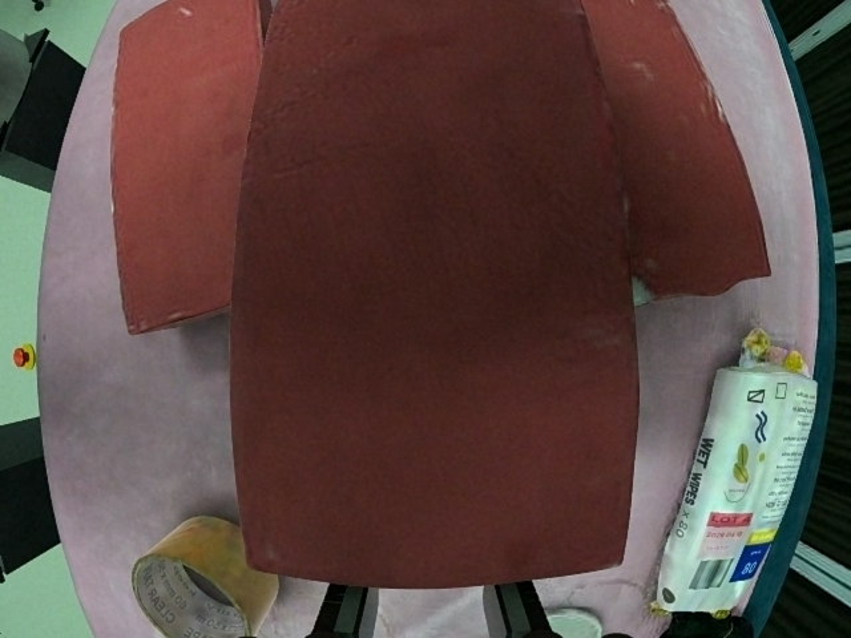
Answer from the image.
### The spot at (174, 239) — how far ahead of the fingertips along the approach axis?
81 mm

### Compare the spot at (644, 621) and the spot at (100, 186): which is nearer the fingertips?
The spot at (644, 621)

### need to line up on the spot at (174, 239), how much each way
136 mm left and 128 mm up

